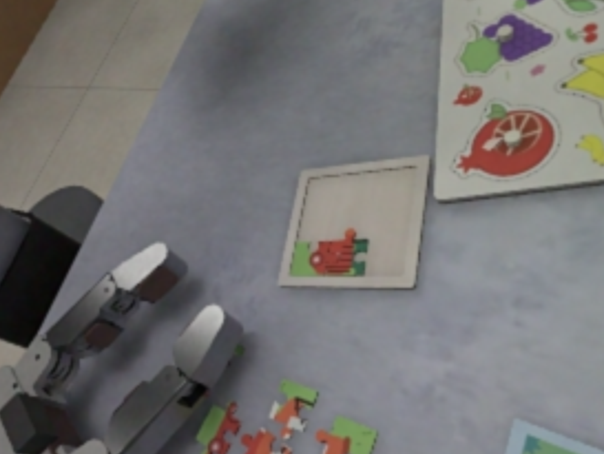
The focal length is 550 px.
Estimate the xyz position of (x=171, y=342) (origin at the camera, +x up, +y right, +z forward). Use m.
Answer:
(-0.101, -0.116, 0.460)

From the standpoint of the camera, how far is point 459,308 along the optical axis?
373 mm

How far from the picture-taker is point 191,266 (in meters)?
0.491

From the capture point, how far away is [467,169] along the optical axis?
0.411 m

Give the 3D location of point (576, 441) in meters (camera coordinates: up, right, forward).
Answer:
(-0.116, 0.143, 0.309)

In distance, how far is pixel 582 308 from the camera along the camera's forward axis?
0.344m

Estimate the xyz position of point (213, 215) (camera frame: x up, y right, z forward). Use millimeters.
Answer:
(9, -87, 509)

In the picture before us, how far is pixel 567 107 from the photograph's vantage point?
1.321ft

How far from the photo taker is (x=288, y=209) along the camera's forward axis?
474mm

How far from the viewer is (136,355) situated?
1.541 feet

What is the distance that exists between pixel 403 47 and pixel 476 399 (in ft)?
1.000

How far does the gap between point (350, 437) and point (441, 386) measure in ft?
0.218

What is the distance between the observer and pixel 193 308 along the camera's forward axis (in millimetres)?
467

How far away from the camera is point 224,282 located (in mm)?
466
